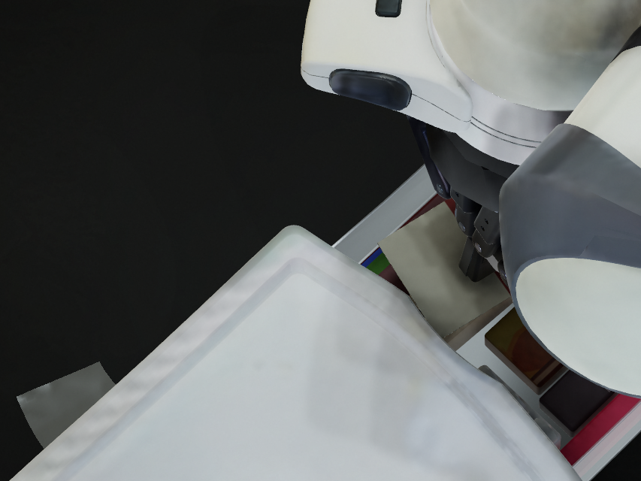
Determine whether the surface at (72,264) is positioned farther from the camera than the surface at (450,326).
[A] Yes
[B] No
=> A
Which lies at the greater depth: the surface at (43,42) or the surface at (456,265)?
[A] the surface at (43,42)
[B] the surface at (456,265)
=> A
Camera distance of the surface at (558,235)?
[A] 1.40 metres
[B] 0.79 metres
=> B
